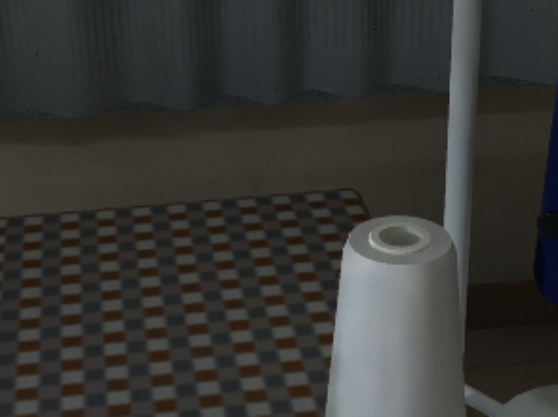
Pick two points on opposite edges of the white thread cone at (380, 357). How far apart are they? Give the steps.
Physical size ≈ 5.1 cm
Edge pixels: (331, 357), (462, 357)
Apparent size = 462 - 331 = 131 px
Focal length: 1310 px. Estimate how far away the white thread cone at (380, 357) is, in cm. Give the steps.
Depth = focal length * physical size / apparent size = 1310 * 5.1 / 131 = 51.0 cm
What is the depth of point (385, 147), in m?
2.167
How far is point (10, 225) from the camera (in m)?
1.093
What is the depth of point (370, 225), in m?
0.514
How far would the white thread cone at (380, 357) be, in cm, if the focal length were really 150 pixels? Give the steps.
Depth = focal length * physical size / apparent size = 150 * 5.1 / 131 = 5.8 cm
